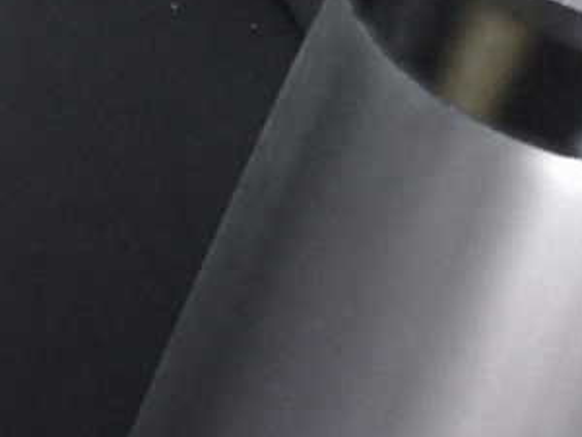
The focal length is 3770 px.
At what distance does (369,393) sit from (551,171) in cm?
5.3

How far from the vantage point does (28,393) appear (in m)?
0.858

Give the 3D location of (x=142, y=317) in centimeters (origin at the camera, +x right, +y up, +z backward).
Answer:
(-3.5, -2.4, -89.8)

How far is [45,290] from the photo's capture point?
895 mm

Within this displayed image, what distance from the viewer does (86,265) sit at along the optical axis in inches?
35.78

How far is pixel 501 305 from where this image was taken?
632mm

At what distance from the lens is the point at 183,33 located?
1.016 m

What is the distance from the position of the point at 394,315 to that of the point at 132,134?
0.335m

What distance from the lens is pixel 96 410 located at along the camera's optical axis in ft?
2.825

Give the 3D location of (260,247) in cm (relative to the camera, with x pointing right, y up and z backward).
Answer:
(-0.5, -0.5, -65.5)

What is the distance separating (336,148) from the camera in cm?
63.8

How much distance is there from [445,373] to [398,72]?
52 millimetres

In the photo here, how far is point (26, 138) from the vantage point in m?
0.947

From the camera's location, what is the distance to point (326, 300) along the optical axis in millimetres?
643

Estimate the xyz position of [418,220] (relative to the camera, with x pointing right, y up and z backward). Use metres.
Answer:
(0.021, 0.000, -0.629)
